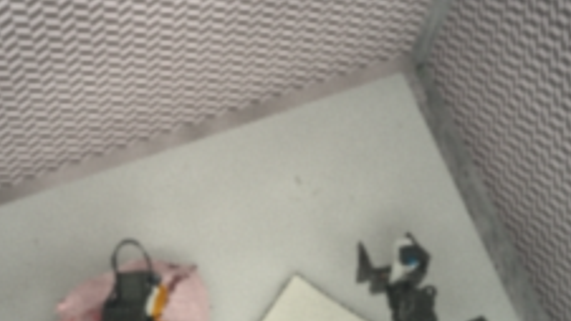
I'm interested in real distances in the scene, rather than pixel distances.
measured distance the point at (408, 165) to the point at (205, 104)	0.44 m
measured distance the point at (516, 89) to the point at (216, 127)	0.64 m
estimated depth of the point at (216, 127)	2.65 m
